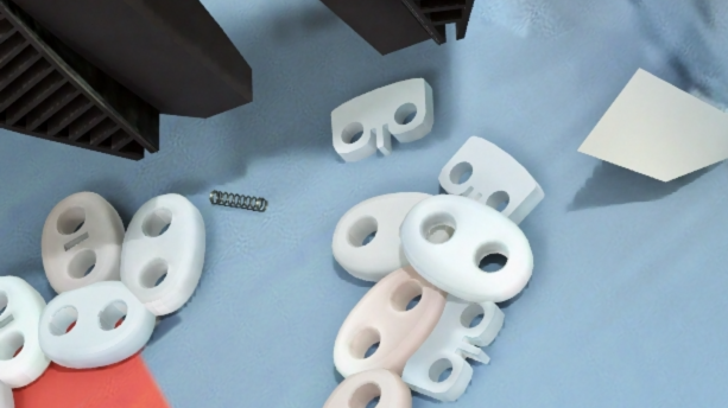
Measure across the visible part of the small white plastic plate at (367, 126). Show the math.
Actual span ≈ 1.8 cm
Endpoints: (332, 138), (433, 106)
Span in the image = √((433 − 332)² + (138 − 106)²) = 106 px
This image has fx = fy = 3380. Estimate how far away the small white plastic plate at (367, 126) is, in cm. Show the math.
Depth = focal length × actual span ÷ span in the image = 3380 × 1.8 ÷ 106 = 57.4 cm
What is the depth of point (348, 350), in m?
0.544
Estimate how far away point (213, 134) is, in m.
0.590
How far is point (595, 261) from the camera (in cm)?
53.7
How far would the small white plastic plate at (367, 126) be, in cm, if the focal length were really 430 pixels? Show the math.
Depth = focal length × actual span ÷ span in the image = 430 × 1.8 ÷ 106 = 7.3 cm
